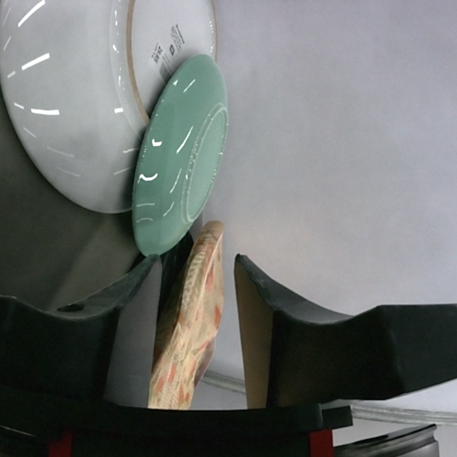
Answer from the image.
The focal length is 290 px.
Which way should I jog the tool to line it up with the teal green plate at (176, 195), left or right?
left
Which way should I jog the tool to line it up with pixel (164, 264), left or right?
left
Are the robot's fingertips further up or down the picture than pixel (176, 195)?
down
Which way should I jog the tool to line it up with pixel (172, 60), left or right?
left
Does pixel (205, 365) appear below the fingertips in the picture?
yes
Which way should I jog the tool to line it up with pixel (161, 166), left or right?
left
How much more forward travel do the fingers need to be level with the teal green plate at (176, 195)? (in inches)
1.5
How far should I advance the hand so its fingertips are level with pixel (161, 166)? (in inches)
1.4
